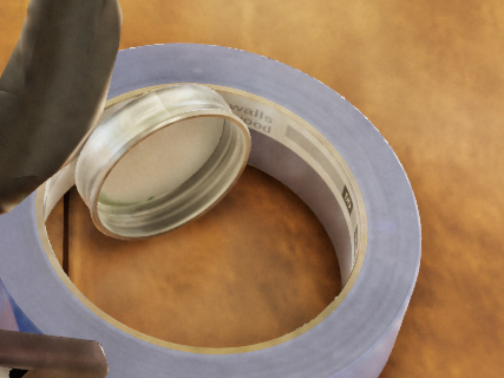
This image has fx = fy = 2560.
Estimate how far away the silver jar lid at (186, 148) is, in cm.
63.6
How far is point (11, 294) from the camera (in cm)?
60.1
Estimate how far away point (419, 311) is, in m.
0.65
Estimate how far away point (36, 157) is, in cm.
29.4
